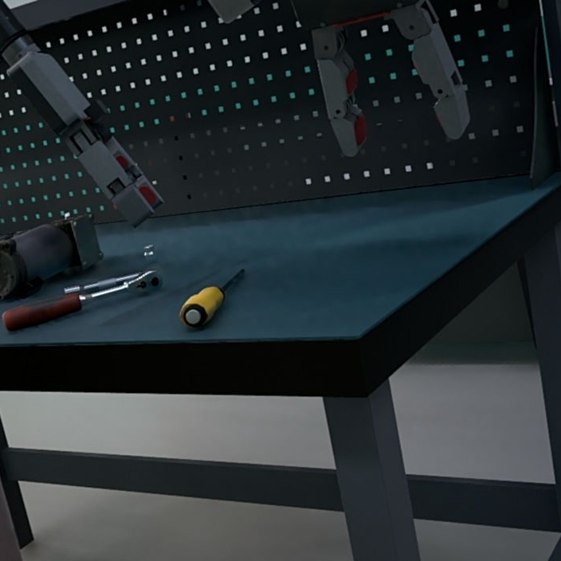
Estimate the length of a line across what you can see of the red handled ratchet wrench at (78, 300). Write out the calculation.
Real size ≈ 20.2 cm
Endpoints: (4, 322), (162, 277)
Apparent size = √((162 - 4)² + (322 - 277)²) = 164 px
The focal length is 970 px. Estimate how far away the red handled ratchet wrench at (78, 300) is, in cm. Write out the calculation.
Depth = focal length × real size / apparent size = 970 × 20.2 / 164 = 119.5 cm
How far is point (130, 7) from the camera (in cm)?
177.8
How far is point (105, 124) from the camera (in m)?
1.90
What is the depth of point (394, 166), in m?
1.58
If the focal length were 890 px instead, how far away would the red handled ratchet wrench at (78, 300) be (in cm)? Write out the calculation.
Depth = focal length × real size / apparent size = 890 × 20.2 / 164 = 109.6 cm
